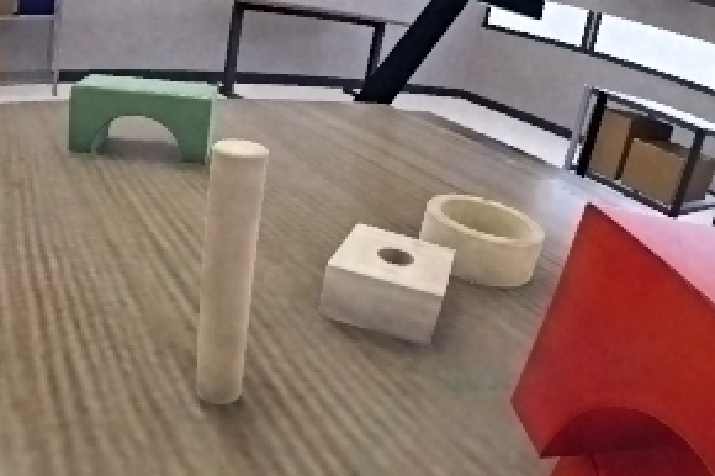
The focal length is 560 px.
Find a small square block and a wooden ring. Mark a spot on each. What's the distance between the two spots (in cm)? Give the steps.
Small square block: pixel (395, 284), depth ≈ 12.9 cm
Wooden ring: pixel (486, 228), depth ≈ 19.7 cm
Offset in the image plane ≈ 4.3 cm
Depth offset = 19.7 - 12.9 = 6.8 cm
Total distance = sqrt(offset in the image plane^2 + depth offset^2) = sqrt(4.3^2 + 6.8^2) = 8.0 cm
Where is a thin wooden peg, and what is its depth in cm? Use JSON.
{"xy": [225, 262], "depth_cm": 8.8}
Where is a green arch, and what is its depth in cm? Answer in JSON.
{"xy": [191, 119], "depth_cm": 21.7}
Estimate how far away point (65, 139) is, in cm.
22.9
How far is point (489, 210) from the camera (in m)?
0.20
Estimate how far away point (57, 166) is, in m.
0.20
